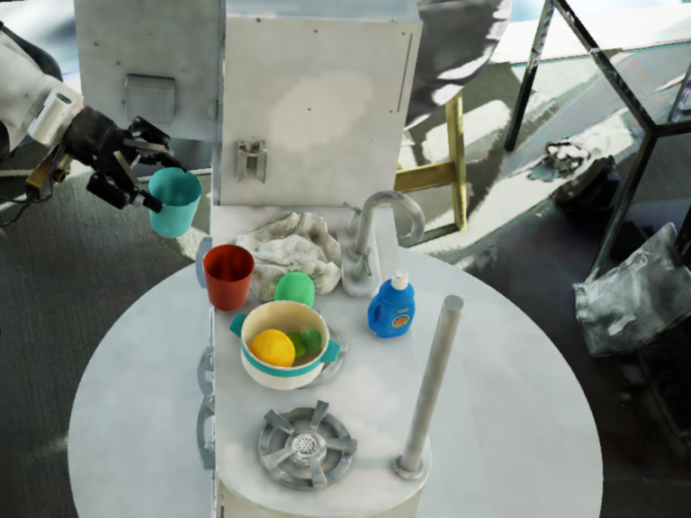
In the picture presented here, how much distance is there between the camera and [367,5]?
168.5 centimetres

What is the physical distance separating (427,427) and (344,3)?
0.629 meters

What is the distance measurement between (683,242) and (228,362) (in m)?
1.853

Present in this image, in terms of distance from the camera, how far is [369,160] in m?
1.860

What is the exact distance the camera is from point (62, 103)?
152.2cm

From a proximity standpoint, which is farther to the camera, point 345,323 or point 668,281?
point 668,281

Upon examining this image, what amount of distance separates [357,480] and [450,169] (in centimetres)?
205.5

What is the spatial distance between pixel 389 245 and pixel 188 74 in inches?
19.06

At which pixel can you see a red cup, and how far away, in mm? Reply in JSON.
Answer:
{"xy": [220, 274], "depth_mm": 1771}

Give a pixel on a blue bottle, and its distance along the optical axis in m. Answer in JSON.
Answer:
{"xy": [387, 317], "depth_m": 1.710}

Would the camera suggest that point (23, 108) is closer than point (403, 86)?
Yes

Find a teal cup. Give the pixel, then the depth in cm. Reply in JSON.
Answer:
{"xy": [174, 189], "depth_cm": 167.7}

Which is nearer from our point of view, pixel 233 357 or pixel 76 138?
pixel 76 138

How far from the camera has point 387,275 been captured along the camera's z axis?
1841 mm

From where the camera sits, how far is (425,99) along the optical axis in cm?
326.0

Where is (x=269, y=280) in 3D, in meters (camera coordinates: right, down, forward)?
(-0.116, 0.032, 1.756)

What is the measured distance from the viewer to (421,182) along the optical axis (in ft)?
11.491

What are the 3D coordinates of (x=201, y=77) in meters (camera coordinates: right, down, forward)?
(-0.254, -0.320, 2.037)

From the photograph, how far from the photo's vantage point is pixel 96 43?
198.5cm

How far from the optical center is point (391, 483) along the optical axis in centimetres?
158.2
